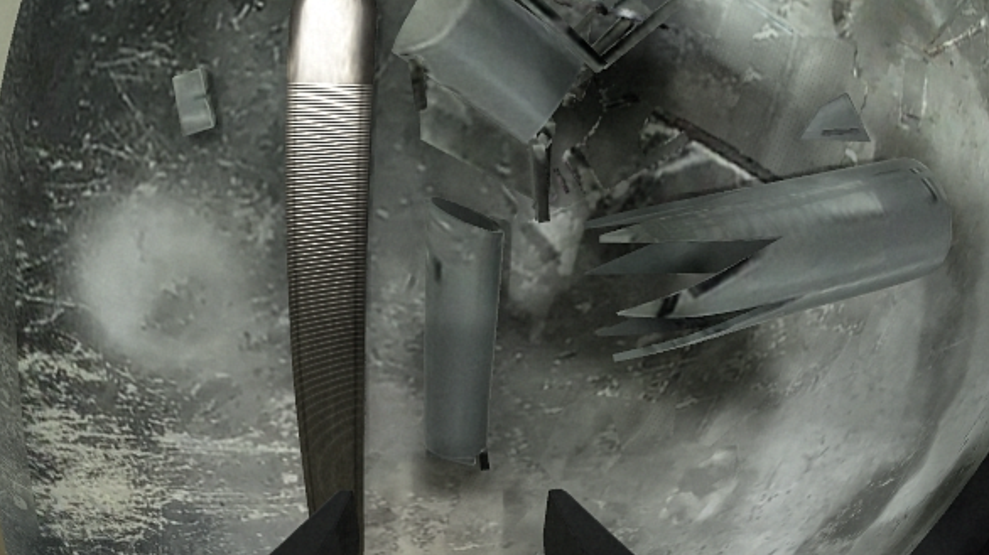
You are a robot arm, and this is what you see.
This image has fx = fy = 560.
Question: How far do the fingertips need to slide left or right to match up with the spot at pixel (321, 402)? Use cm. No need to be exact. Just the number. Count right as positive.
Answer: -4

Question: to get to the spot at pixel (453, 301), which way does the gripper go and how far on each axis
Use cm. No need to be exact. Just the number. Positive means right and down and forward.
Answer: [0, -3, 5]

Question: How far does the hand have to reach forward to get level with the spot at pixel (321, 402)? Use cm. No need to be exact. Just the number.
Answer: 7

